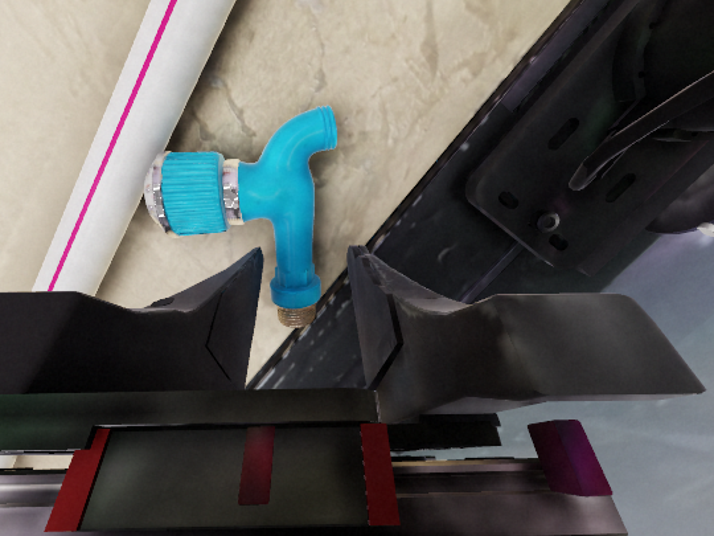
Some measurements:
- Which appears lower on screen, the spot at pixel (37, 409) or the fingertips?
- The spot at pixel (37, 409) is lower in the image.
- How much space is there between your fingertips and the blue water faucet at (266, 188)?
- Estimated at 0.036 metres.
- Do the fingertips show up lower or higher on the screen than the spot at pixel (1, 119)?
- In the photo, the fingertips appear lower than the spot at pixel (1, 119).
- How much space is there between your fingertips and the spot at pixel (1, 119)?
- Estimated at 0.161 metres.
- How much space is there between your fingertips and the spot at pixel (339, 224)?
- Estimated at 0.023 metres.
